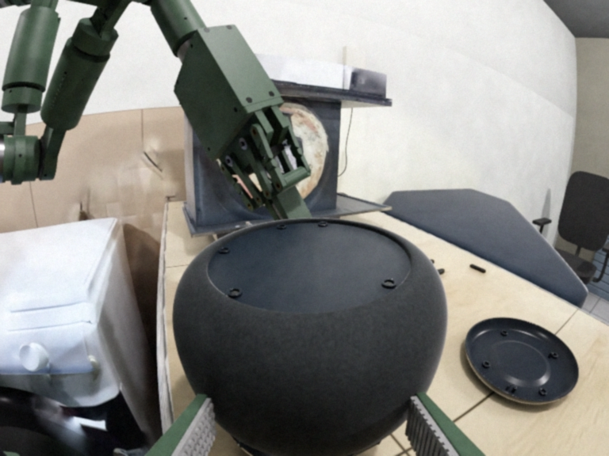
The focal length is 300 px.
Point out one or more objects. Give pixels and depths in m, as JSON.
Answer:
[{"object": "dark round cover", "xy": [545, 363], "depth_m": 0.243}]

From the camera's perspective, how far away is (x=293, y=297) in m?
0.129

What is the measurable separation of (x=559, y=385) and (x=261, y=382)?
0.328 metres

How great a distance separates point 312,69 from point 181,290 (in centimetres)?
53.1

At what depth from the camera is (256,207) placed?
0.922 ft

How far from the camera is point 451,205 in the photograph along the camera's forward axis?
1006 millimetres

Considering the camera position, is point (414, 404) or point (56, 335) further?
point (56, 335)

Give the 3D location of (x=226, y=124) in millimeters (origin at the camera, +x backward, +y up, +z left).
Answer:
(-236, 86, 65)

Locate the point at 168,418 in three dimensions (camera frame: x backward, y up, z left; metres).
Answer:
(-0.203, -0.161, 0.115)

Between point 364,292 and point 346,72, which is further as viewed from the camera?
point 346,72

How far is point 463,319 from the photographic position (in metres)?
0.352

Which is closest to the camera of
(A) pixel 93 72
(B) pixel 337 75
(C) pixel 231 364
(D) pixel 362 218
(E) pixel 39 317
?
(C) pixel 231 364

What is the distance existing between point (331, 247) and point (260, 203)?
0.107m

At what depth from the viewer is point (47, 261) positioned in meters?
0.511

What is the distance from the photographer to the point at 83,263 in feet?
1.725

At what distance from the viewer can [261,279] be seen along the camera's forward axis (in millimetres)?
144

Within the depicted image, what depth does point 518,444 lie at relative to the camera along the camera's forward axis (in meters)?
0.164

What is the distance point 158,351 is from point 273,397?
245 mm
